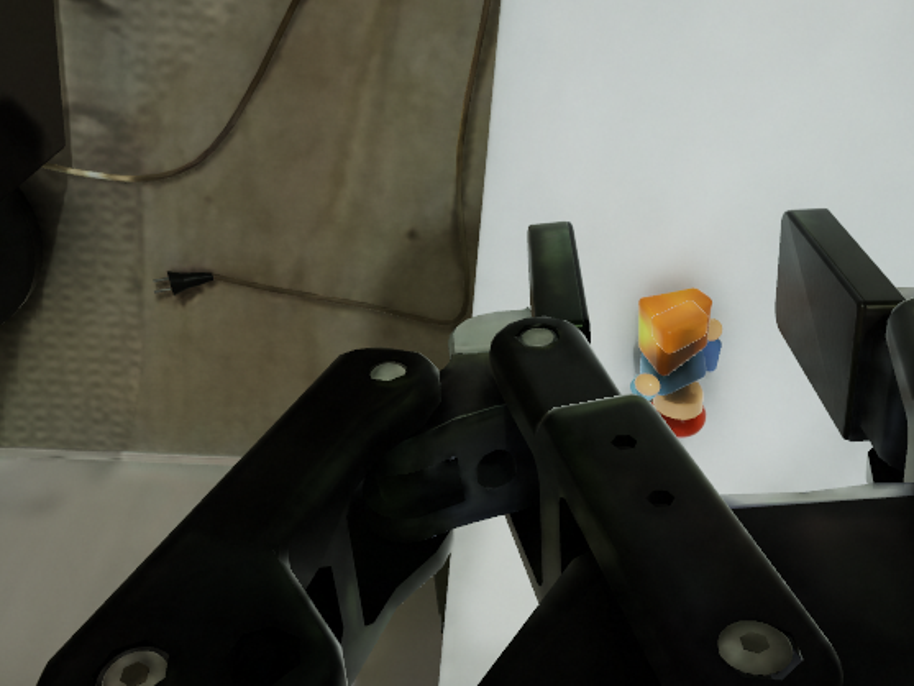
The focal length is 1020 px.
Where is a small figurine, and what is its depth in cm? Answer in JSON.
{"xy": [667, 361], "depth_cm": 22.6}
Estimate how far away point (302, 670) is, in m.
0.08
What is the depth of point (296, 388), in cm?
109.6
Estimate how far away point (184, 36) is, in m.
0.93
